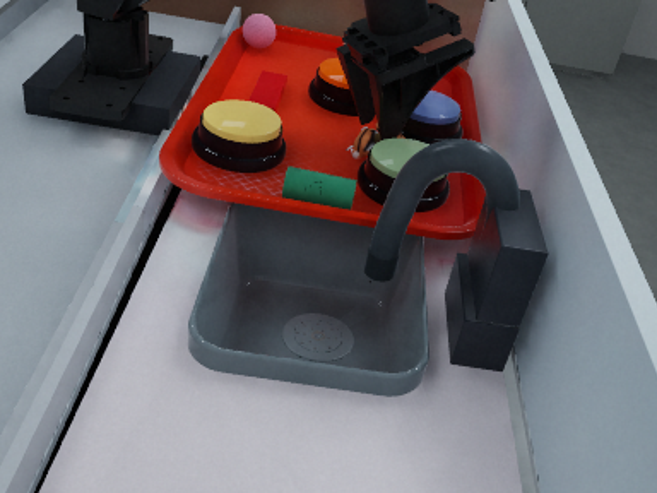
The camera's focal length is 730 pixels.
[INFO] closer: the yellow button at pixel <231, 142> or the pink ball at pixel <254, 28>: the yellow button
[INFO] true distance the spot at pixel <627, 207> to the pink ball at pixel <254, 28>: 1810 mm
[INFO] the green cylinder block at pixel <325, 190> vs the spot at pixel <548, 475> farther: the green cylinder block at pixel <325, 190>
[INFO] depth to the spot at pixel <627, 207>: 2327 mm
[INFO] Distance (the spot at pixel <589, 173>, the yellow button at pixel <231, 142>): 310 mm
